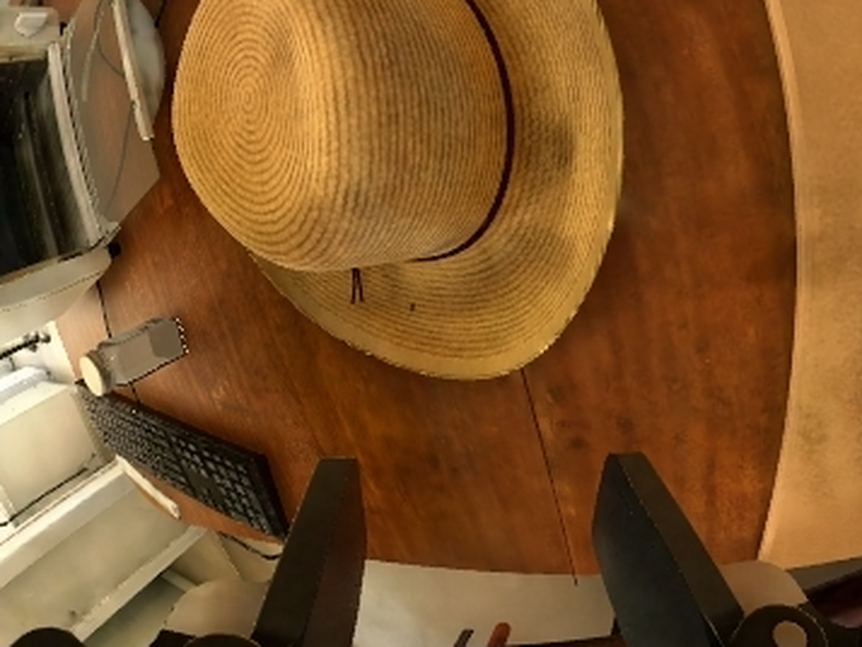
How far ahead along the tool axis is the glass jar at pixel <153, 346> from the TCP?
I'd say 30.3 cm.

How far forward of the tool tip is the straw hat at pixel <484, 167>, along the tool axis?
Around 13.7 cm forward.

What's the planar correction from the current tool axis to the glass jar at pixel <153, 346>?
The alignment correction needed for the glass jar at pixel <153, 346> in gripper coordinates is 28.9 cm to the left and 8.5 cm down.

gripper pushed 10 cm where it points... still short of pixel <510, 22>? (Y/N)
Y.

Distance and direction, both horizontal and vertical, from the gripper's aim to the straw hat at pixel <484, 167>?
1.0 cm to the right and 5.7 cm up.

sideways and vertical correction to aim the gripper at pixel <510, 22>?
Go 2.4 cm to the right and 13.1 cm up.

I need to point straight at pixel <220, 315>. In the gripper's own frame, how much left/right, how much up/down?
The in-plane displacement from the gripper axis to pixel <220, 315> amounts to 21.0 cm to the left and 5.8 cm down.

